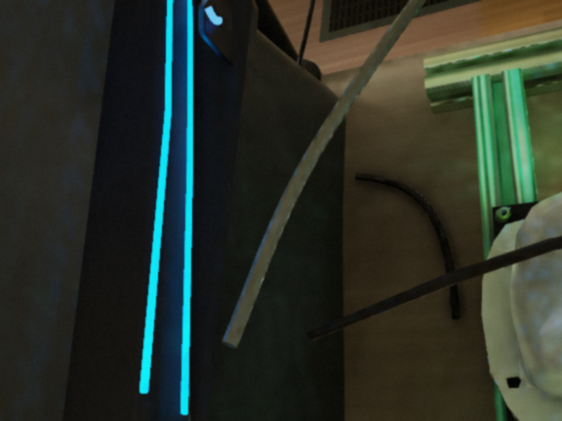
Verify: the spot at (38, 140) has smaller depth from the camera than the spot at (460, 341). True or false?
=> true
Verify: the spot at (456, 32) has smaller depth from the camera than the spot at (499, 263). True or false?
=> false
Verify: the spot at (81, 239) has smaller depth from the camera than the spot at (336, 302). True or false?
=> true
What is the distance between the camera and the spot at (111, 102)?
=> 36.3 centimetres
